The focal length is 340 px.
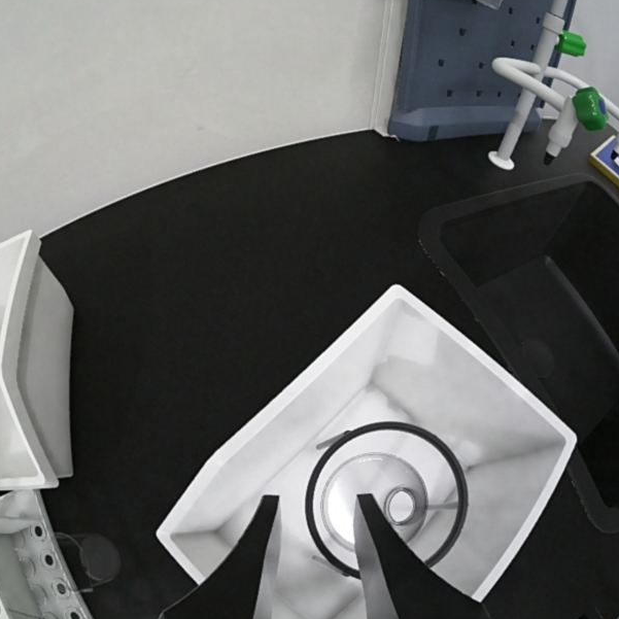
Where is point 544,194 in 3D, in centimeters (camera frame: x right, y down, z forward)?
(40.3, -20.0, 46.1)

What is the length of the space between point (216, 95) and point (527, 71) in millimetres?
437

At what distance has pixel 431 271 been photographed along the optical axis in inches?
14.19

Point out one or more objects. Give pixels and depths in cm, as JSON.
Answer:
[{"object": "black tripod stand", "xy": [334, 445], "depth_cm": 14.8}, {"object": "small clear glass beaker", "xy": [90, 563], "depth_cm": 15.9}]

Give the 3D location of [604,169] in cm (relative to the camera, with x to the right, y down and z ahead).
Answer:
(68.9, -33.2, 53.0)

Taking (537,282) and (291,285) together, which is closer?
(291,285)

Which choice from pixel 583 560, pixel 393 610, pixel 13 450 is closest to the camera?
pixel 393 610

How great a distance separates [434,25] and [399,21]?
5.1 cm

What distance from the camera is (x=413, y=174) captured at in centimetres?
45.4

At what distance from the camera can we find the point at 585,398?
525mm

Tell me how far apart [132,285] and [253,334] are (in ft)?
0.519

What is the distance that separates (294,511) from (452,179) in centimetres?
47.6

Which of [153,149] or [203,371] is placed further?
[153,149]

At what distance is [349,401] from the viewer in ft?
0.916

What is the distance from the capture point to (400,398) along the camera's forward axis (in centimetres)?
27.1

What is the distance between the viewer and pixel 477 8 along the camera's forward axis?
32.5cm

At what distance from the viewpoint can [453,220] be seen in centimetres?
40.7

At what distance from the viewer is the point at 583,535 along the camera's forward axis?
0.203 metres
